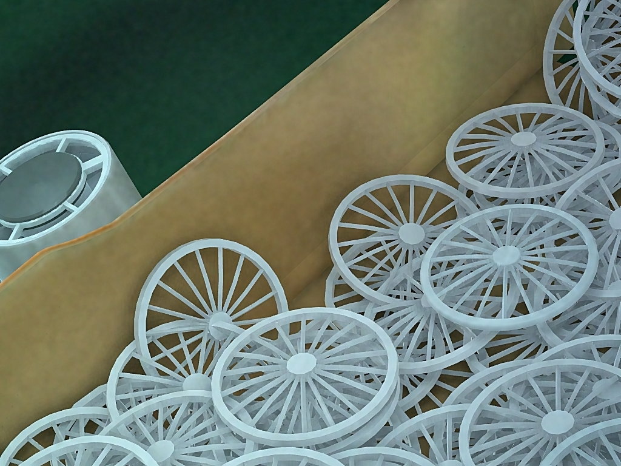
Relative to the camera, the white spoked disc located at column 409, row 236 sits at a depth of 50.7 centimeters.
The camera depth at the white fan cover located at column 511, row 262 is 46.5 centimeters.
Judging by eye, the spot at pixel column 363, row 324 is 45.2 centimeters from the camera.
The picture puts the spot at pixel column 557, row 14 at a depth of 56.5 centimeters.
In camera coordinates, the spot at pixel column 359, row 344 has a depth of 45.5 centimeters.
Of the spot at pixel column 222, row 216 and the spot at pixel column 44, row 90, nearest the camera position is the spot at pixel column 222, row 216.
